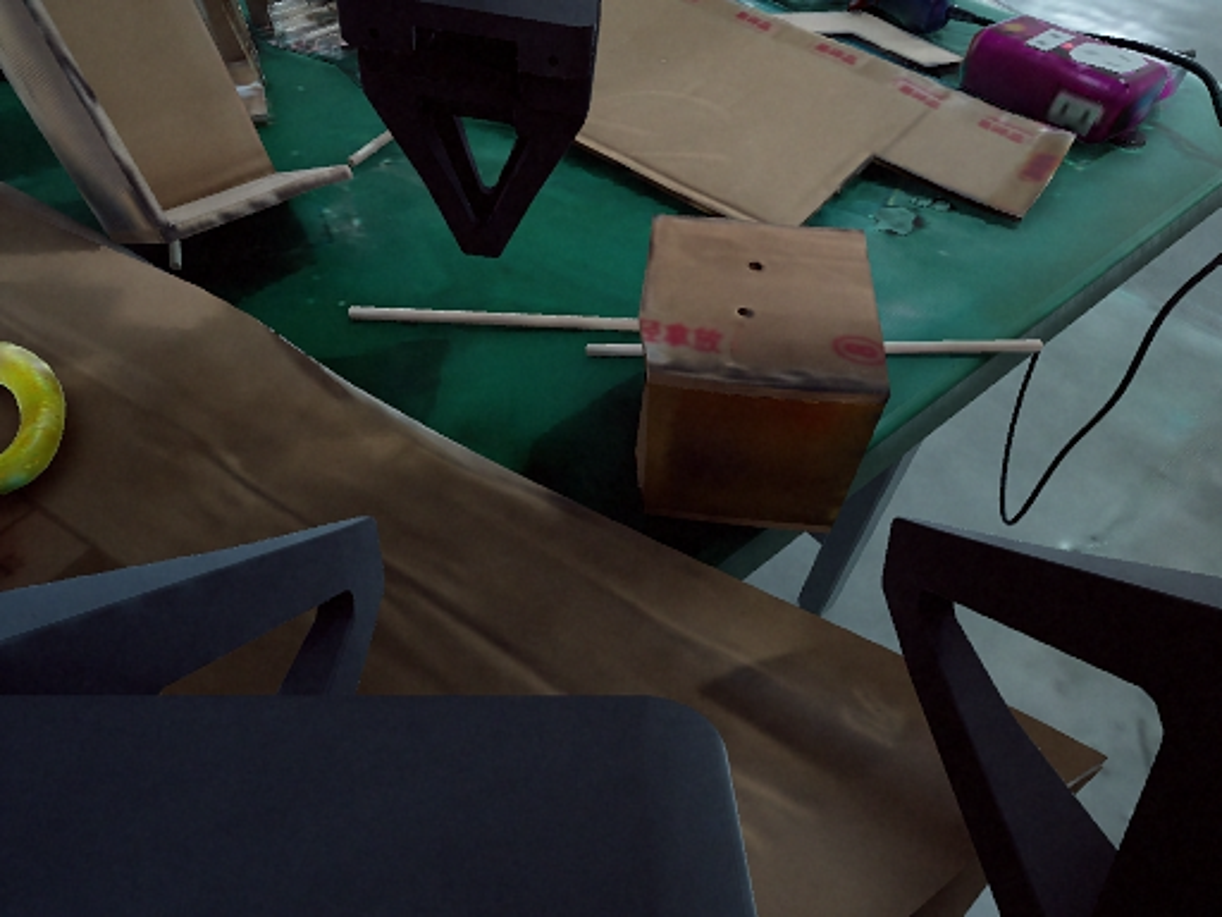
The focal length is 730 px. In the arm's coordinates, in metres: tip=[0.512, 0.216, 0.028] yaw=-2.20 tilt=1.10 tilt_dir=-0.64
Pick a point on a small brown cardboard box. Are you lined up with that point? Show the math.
Small brown cardboard box: pixel (779, 357)
Going straight down, the gripper lands at: (622, 684)
Error right in the picture ≈ 0.043 m
Error up in the picture ≈ 0.082 m
Picture right, in the arm's axes = (cos(yaw), sin(yaw)) = (cos(-2.20), sin(-2.20)) = (-0.589, -0.808)
Picture up, in the arm's axes = (-sin(yaw), cos(yaw)) = (0.808, -0.589)
Move = error right × picture right + error up × picture up = 0.043 × (-0.589, -0.808) + 0.082 × (0.808, -0.589) = (0.041, -0.083) m
Goal = tip + move = (0.512, 0.216) + (0.041, -0.083) = (0.553, 0.133) m
Length of the move = √(0.041² + (-0.083)²) = 0.093 m
Lined up (within 0.02 m)? 0.093 ≥ 0.02, so no
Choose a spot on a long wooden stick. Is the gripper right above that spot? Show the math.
Long wooden stick: pixel (509, 318)
Going straight down, the gripper lands at: (622, 684)
Error right in the picture ≈ -0.047 m
Error up in the picture ≈ 0.176 m
Picture right, in the arm's axes = (cos(yaw), sin(yaw)) = (cos(-2.20), sin(-2.20)) = (-0.589, -0.808)
Picture up, in the arm's axes = (-sin(yaw), cos(yaw)) = (0.808, -0.589)
Move = error right × picture right + error up × picture up = -0.047 × (-0.589, -0.808) + 0.176 × (0.808, -0.589) = (0.170, -0.066) m
Goal = tip + move = (0.512, 0.216) + (0.170, -0.066) = (0.682, 0.150) m
Length of the move = √(0.170² + (-0.066)²) = 0.182 m
Lined up (within 0.02 m)? 0.182 ≥ 0.02, so no
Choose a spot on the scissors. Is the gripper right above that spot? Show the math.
Scissors: pixel (17, 462)
Going straight down, the gripper lands at: (622, 684)
Error right in the picture ≈ -0.161 m
Error up in the picture ≈ 0.052 m
Picture right, in the arm's axes = (cos(yaw), sin(yaw)) = (cos(-2.20), sin(-2.20)) = (-0.589, -0.808)
Picture up, in the arm's axes = (-sin(yaw), cos(yaw)) = (0.808, -0.589)
Move = error right × picture right + error up × picture up = -0.161 × (-0.589, -0.808) + 0.052 × (0.808, -0.589) = (0.137, 0.099) m
Goal = tip + move = (0.512, 0.216) + (0.137, 0.099) = (0.649, 0.315) m
Length of the move = √(0.137² + 0.099²) = 0.169 m
Lined up (within 0.02 m)? 0.169 ≥ 0.02, so no
